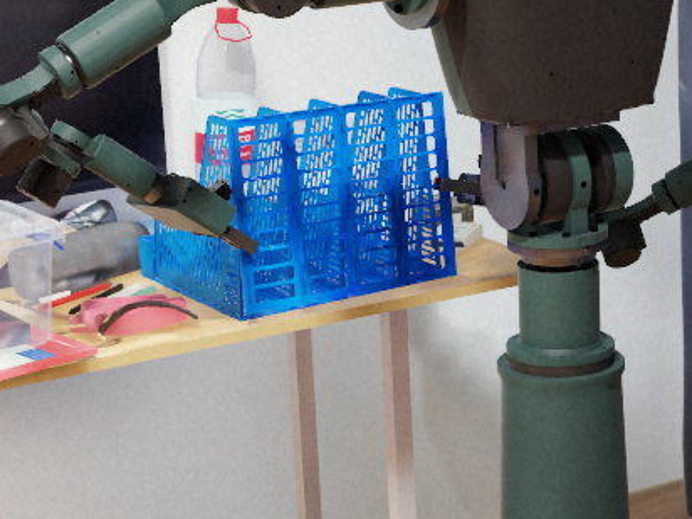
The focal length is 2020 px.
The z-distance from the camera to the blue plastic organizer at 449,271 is 2.79m.
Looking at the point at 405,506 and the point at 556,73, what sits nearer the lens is the point at 556,73.
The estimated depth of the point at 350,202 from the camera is 2.69m.
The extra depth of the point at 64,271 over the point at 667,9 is 0.41m.
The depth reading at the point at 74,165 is 2.46m.
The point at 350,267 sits 2.70m from the camera.
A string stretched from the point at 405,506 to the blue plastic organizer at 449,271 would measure 0.46m.
